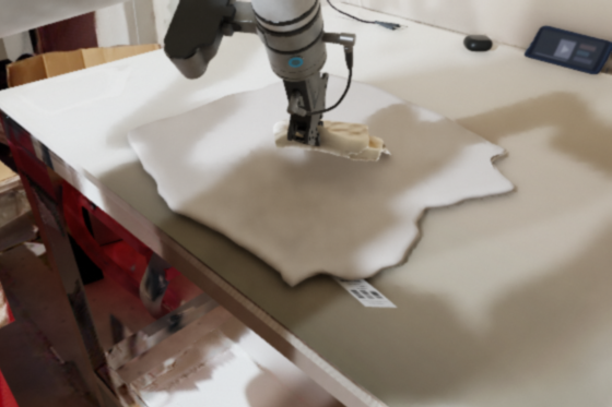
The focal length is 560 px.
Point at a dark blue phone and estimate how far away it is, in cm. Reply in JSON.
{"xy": [561, 51], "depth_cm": 110.1}
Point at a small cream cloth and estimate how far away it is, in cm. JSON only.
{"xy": [331, 138], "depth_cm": 67.0}
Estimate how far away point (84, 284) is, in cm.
190.2
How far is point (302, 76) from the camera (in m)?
0.531
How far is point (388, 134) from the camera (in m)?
0.836
